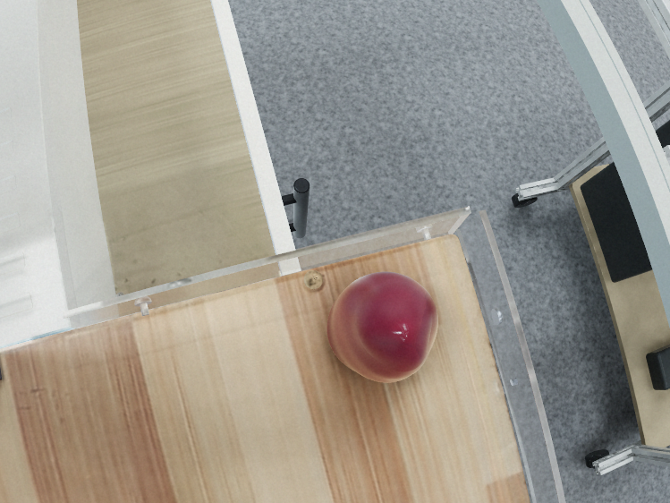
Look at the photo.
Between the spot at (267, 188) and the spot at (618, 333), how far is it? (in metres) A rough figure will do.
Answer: ~0.65 metres.
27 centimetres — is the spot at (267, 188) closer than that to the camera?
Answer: No.
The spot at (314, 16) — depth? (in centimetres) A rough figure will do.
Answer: ~94 centimetres.
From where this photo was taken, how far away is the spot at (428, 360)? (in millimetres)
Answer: ~212 millimetres.
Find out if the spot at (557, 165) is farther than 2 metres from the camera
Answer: No.
